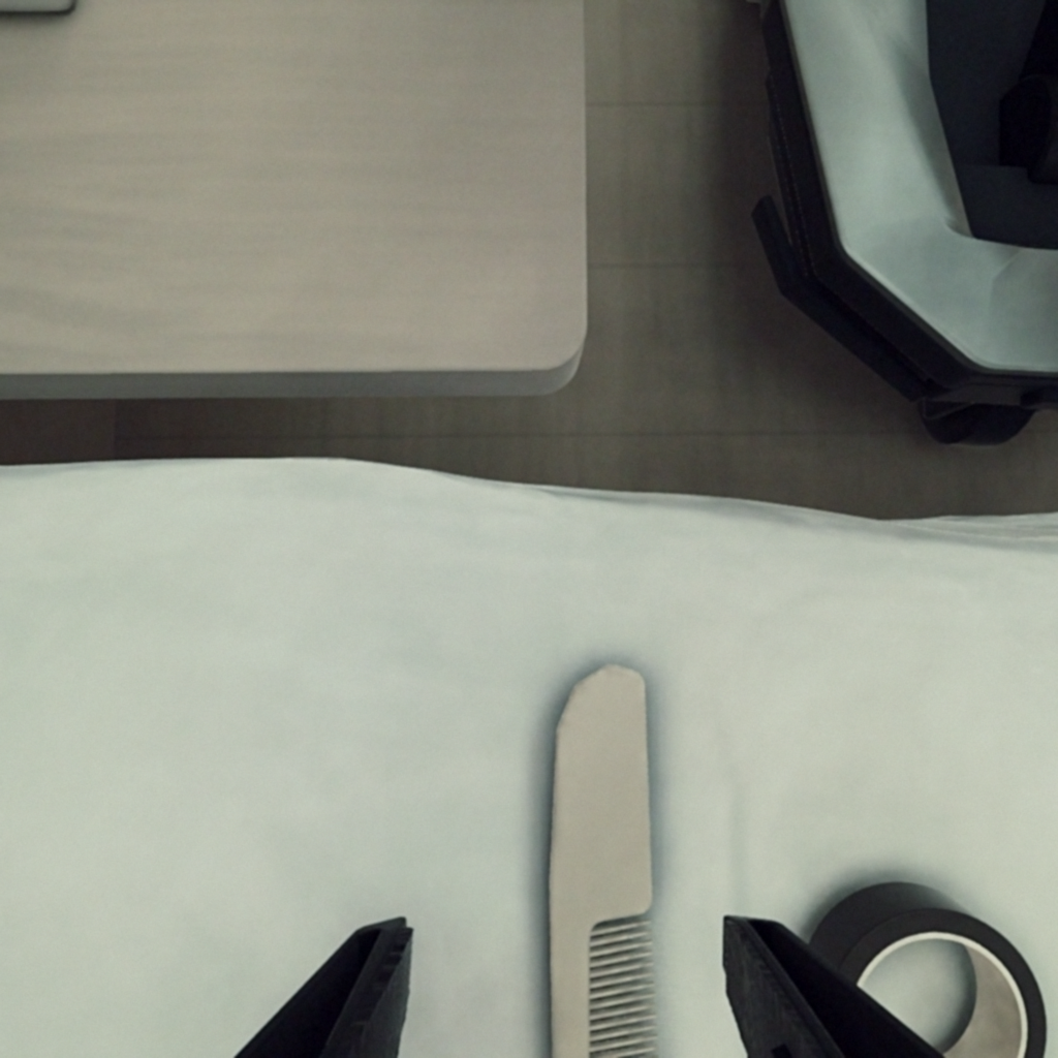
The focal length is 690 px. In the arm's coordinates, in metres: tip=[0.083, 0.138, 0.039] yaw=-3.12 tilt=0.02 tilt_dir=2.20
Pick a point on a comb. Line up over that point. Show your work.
Comb: at (613, 743)
Going straight down, the gripper lands at: (549, 817)
Error right in the image ≈ 0.016 m
Error up in the image ≈ 0.022 m
Image right, in the arm's axes = (cos(yaw), sin(yaw)) = (cos(-3.12), sin(-3.12)) = (-1.000, -0.022)
Image up, in the arm's axes = (-sin(yaw), cos(yaw)) = (0.022, -1.000)
Move = error right * image right + error up * image up = 0.016 * (-1.000, -0.022) + 0.022 * (0.022, -1.000) = (-0.016, -0.022) m
Goal = tip + move = (0.083, 0.138) + (-0.016, -0.022) = (0.067, 0.116) m
Length of the move = sqrt((-0.016)^2 + (-0.022)^2) = 0.027 m
Already lined up (within 0.02 m)? 0.027 >= 0.02, so no
